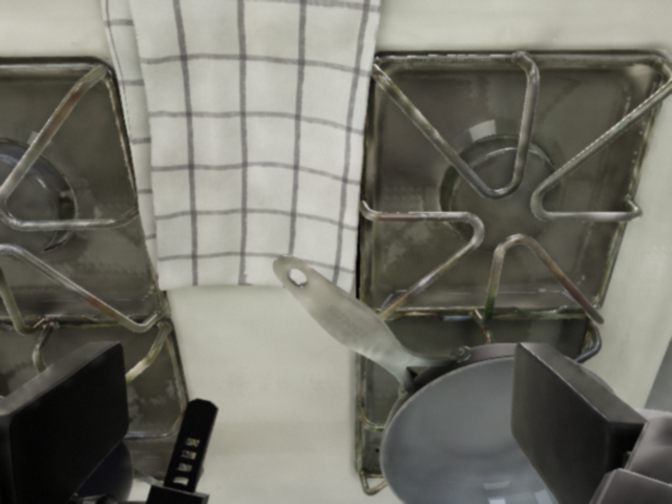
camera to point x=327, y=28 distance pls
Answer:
0.311 metres
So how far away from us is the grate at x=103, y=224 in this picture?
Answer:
0.358 metres
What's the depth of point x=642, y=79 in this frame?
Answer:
0.361 metres
